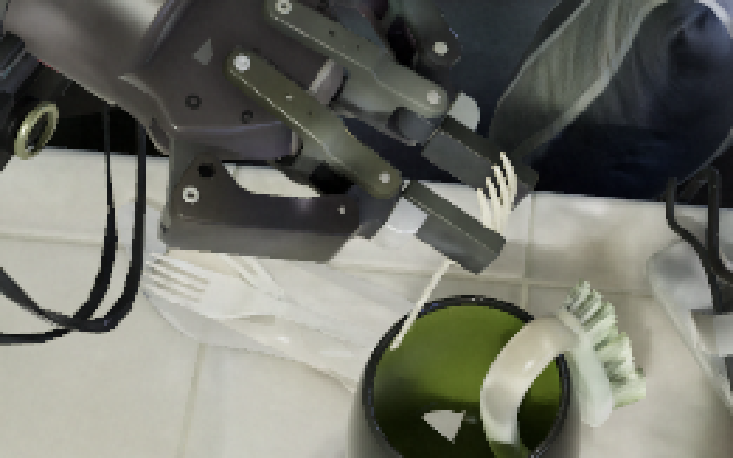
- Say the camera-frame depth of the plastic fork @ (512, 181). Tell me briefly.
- Depth: 52 centimeters.
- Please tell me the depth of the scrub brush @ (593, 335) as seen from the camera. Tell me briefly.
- The depth is 68 centimeters.
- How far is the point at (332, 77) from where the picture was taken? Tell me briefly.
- Somewhere near 52 centimeters.
